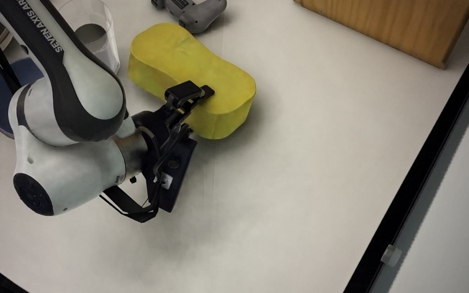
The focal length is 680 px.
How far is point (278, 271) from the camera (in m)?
1.07
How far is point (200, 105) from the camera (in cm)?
108.5
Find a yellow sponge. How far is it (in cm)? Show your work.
Location: (177, 57)
Endpoints: (132, 40), (245, 120)
Span in the image = √((245 − 132)² + (120 − 40)²) = 138 px
Physical span ≈ 23.2 cm
Distance = focal length × physical span ÷ span in the image = 680 × 23.2 ÷ 138 = 114.3 cm
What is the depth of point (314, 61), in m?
1.23
